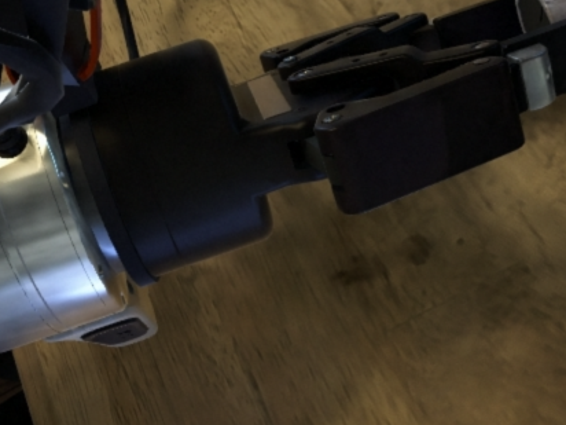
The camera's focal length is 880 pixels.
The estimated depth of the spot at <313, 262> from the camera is 15.3 in.
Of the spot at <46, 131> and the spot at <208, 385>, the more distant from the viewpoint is the spot at <208, 385>.
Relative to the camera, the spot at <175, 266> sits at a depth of 11.5 in.
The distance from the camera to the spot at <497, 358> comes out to 13.9 in.
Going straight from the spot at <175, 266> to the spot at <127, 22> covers 6.6 in.
